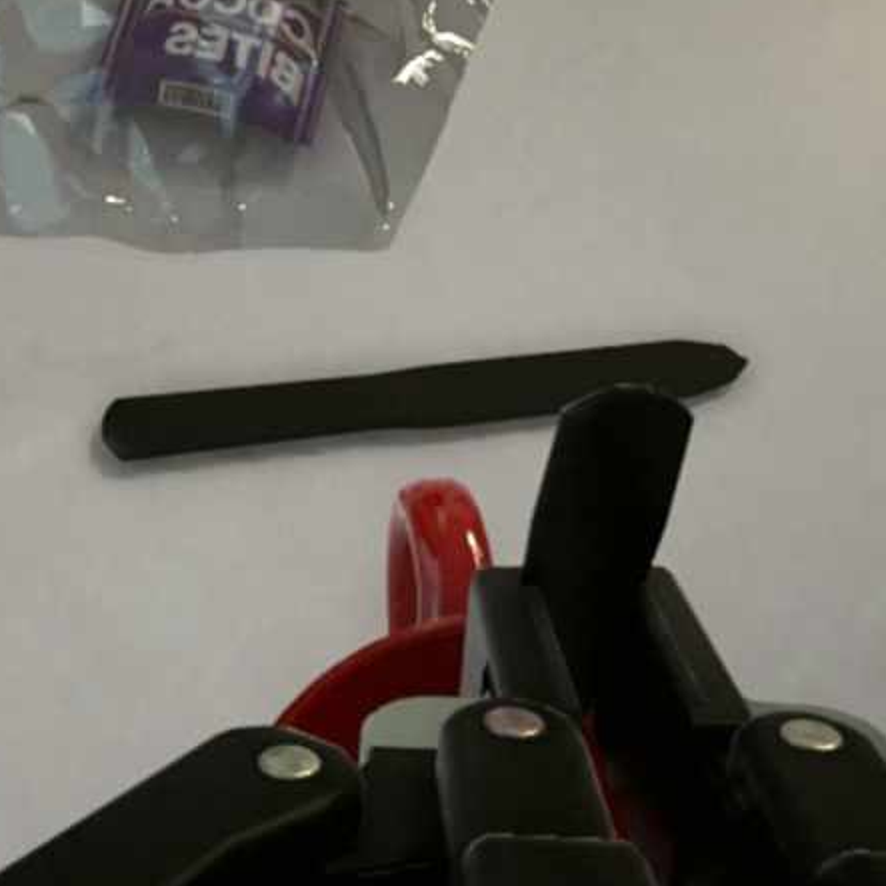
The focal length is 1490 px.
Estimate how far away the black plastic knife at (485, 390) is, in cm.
35.7
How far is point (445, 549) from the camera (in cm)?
23.1
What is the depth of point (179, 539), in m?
0.34
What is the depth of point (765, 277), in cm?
37.1
